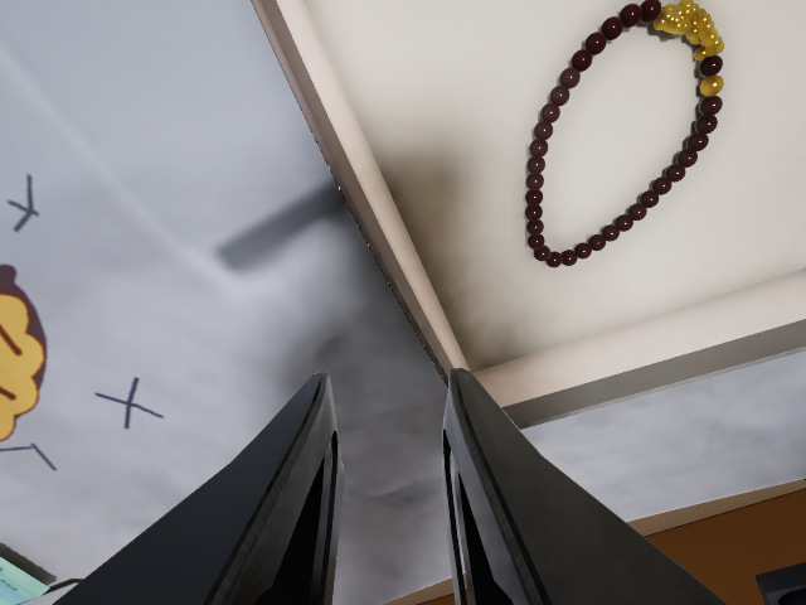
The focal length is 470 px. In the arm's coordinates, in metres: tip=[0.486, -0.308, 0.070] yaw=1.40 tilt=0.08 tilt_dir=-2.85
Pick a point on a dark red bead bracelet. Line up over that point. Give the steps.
Dark red bead bracelet: pixel (685, 14)
Going straight down, the gripper lands at: (396, 254)
Error right in the picture ≈ 0.076 m
Error up in the picture ≈ 0.068 m
Picture right, in the arm's axes = (cos(yaw), sin(yaw)) = (cos(1.40), sin(1.40)) = (0.170, 0.985)
Picture up, in the arm's axes = (-sin(yaw), cos(yaw)) = (-0.985, 0.170)
Move = error right × picture right + error up × picture up = 0.076 × (0.170, 0.985) + 0.068 × (-0.985, 0.170) = (-0.054, 0.086) m
Goal = tip + move = (0.486, -0.308) + (-0.054, 0.086) = (0.432, -0.222) m
Length of the move = √((-0.054)² + 0.086²) = 0.102 m
Lined up to begin with (within 0.02 m)? 0.102 ≥ 0.02, so no
